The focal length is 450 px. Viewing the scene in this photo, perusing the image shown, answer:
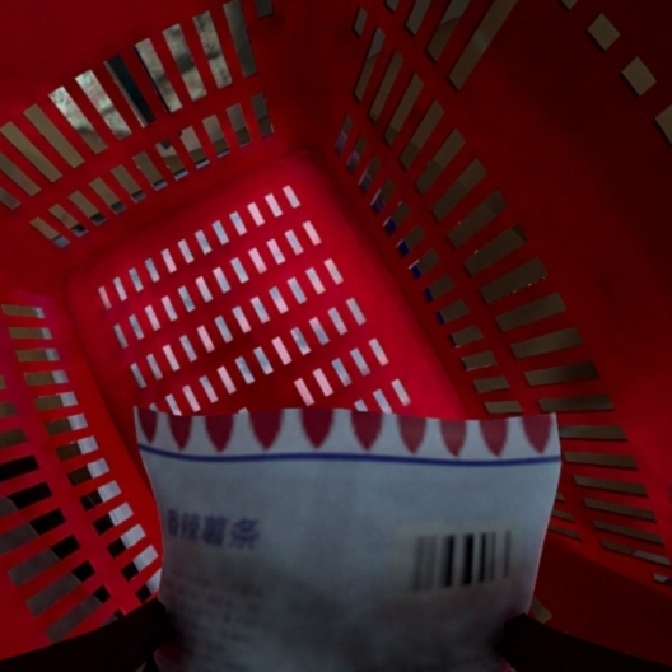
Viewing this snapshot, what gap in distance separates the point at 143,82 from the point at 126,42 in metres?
0.023

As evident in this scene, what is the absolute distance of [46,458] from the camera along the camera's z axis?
0.169m

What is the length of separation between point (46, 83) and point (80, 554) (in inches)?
7.60

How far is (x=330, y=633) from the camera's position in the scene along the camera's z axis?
79mm

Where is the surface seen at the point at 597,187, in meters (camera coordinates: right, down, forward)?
(0.068, -0.037, 0.098)

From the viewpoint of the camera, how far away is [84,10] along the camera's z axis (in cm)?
10.9

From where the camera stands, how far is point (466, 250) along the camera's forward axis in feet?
0.554

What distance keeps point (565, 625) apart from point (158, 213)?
311mm

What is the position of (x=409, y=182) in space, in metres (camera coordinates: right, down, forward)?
(0.031, -0.065, 0.181)

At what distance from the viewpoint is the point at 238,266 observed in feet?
0.821

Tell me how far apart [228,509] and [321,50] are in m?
0.189

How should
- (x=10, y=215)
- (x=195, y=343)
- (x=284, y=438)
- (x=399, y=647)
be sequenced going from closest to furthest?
1. (x=399, y=647)
2. (x=284, y=438)
3. (x=10, y=215)
4. (x=195, y=343)

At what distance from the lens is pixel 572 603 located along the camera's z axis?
0.591 feet

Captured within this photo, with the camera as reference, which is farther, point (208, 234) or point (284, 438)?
point (208, 234)

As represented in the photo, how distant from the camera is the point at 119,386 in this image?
235 millimetres

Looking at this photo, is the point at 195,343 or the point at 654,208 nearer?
the point at 654,208

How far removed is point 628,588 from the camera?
0.157m
